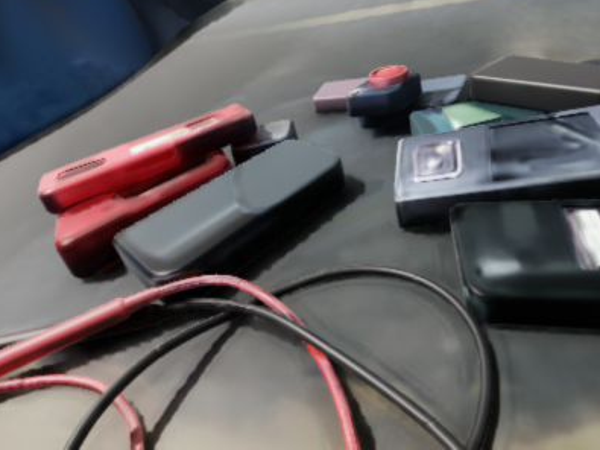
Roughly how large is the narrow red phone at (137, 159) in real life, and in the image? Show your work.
Real size ≈ 11.8 cm
Edge pixels: (39, 199), (251, 114)
Size in the image = √((251 − 39)² + (199 − 114)²) = 228 px
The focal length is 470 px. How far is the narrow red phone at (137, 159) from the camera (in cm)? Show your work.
Distance from the camera = focal length × real size / size in the image = 470 × 11.8 / 228 = 24.3 cm
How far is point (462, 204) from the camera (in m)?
0.188
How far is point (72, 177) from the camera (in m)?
0.243
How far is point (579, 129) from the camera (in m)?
0.195
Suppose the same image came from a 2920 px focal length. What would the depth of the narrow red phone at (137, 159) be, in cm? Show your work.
Distance from the camera = focal length × real size / size in the image = 2920 × 11.8 / 228 = 151.1 cm
